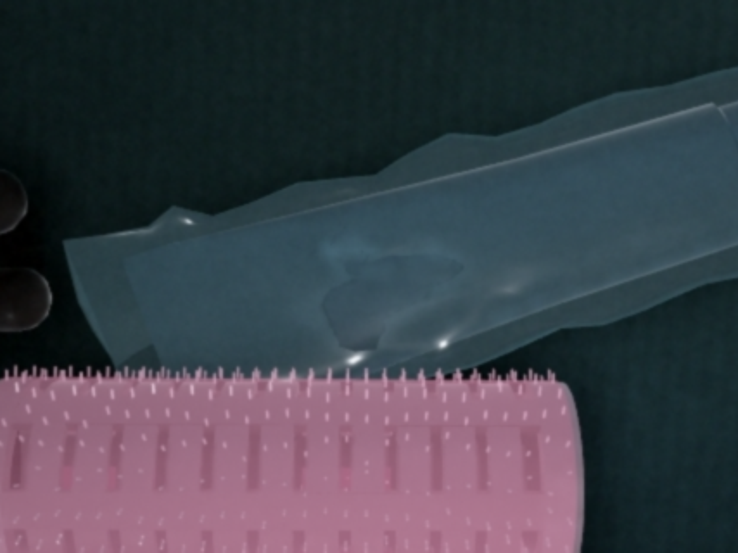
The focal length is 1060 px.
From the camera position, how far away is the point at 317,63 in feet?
0.52

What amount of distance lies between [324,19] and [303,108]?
0.043 ft

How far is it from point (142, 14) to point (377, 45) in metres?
0.04

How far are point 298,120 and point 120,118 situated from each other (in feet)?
0.09

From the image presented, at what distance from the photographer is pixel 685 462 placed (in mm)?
162

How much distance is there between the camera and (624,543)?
0.537 feet

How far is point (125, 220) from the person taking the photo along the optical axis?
161 millimetres

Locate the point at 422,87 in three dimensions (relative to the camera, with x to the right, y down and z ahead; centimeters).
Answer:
(0.8, -2.8, 15.7)

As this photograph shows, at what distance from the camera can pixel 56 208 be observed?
6.33 inches

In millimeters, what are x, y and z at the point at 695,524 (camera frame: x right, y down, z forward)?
(51, 38, 163)

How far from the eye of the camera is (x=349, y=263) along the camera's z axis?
0.487ft

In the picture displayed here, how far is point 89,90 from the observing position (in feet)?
0.52

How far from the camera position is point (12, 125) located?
0.523 feet

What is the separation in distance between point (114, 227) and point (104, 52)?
0.085ft

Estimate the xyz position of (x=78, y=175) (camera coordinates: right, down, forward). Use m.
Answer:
(-0.044, -0.015, 0.160)

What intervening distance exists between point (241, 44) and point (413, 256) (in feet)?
0.14

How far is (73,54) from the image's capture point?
0.518 ft
